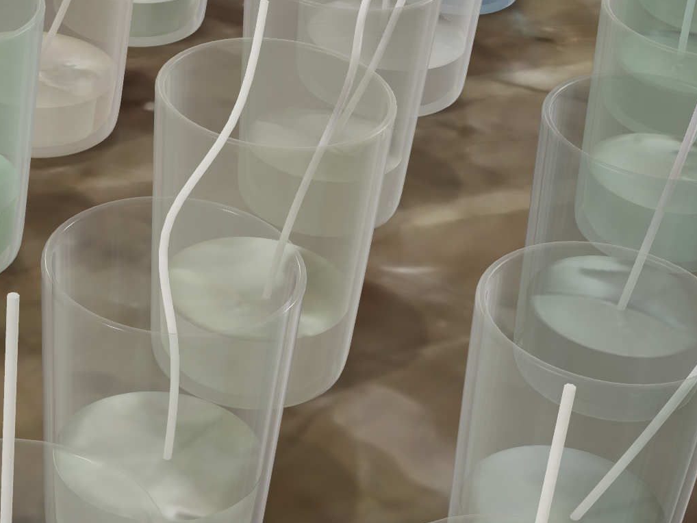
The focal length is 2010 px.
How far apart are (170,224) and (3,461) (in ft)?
0.358

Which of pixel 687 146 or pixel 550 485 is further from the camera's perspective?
pixel 687 146

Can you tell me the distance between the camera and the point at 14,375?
0.316 metres

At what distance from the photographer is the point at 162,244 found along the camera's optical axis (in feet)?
1.395

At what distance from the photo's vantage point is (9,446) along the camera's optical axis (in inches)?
12.72

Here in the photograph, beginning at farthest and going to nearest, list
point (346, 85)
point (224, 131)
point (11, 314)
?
1. point (346, 85)
2. point (224, 131)
3. point (11, 314)

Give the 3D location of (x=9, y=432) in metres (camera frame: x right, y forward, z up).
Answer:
(-0.054, 0.322, -0.027)

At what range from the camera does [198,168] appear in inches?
16.79

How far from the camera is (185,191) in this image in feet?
1.395

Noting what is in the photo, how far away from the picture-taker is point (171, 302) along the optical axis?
431mm

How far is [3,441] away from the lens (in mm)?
323

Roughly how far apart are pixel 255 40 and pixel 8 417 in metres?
0.132

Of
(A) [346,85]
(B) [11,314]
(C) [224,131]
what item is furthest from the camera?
(A) [346,85]

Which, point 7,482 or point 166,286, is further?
point 166,286

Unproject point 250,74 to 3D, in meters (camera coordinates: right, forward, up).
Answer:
(-0.021, 0.427, 0.040)

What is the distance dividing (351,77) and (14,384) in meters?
0.188

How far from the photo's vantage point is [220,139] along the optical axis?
42.8cm

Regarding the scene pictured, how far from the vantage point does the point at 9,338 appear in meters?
0.312

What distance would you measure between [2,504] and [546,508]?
0.292ft

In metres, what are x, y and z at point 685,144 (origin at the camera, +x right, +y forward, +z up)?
(0.082, 0.489, 0.029)

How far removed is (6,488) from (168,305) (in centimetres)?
10.8
